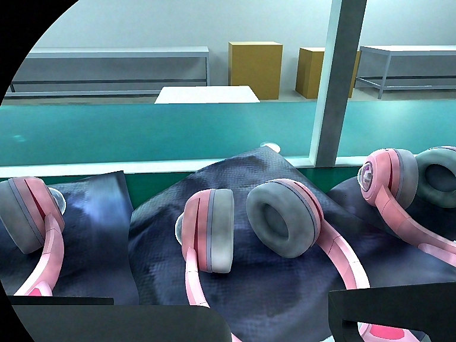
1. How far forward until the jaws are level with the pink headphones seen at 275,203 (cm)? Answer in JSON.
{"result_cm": 19.0}
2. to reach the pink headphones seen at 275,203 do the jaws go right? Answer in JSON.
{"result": true}
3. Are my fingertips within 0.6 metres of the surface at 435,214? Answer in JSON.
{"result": true}
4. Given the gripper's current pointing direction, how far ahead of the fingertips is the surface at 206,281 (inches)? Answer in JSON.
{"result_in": 7.6}
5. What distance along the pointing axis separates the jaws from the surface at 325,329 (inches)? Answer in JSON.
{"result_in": 5.7}
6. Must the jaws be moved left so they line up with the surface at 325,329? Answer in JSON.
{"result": false}
